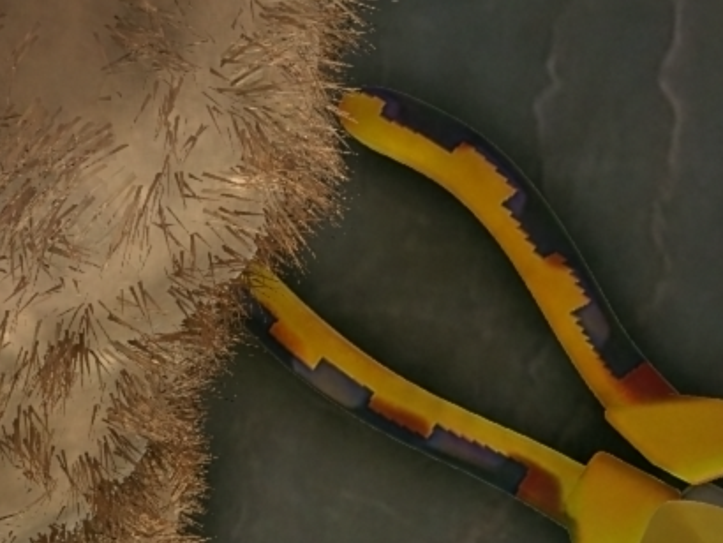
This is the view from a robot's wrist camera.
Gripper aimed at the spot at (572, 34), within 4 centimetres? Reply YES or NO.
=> NO.
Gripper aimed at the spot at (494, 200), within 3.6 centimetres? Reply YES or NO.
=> NO.
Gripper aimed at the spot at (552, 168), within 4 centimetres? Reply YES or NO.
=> NO.
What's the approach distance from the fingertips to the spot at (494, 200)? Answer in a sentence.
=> The remaining forward travel before the fingers are even with the spot at (494, 200) is 9.9 centimetres.
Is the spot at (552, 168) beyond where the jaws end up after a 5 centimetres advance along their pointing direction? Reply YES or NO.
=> YES.
